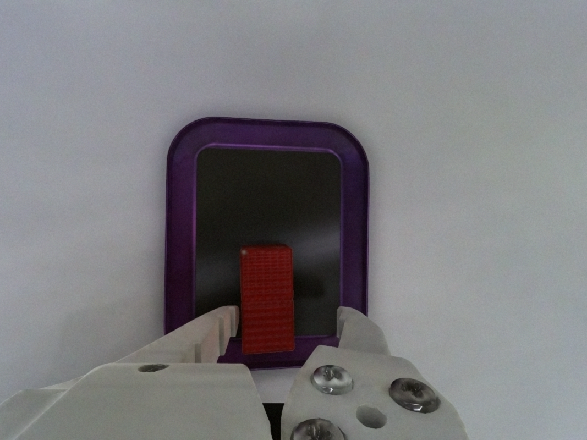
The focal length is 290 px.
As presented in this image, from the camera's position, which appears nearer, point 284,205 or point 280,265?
point 280,265

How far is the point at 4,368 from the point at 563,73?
300 millimetres

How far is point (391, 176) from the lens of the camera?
14.1 cm

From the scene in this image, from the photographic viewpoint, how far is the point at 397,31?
141 mm

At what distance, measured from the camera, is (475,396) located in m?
0.147

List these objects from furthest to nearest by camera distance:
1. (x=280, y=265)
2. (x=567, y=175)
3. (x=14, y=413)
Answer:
(x=567, y=175), (x=280, y=265), (x=14, y=413)

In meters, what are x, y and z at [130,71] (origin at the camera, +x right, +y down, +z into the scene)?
(-0.072, -0.065, 0.124)

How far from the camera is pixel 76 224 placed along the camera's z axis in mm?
120

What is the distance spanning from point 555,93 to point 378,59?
0.098 metres

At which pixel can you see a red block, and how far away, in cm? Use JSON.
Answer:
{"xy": [268, 291], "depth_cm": 11.0}

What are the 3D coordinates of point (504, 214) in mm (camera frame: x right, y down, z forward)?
(108, -3, 149)

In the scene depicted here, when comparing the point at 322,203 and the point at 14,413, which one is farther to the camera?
the point at 322,203

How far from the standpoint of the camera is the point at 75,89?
12.0 centimetres

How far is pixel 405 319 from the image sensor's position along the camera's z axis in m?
0.142

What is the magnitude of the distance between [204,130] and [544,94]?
0.573ft

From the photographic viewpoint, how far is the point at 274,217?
13.1 cm

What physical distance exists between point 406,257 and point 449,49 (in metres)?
0.107

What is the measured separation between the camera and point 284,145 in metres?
0.132
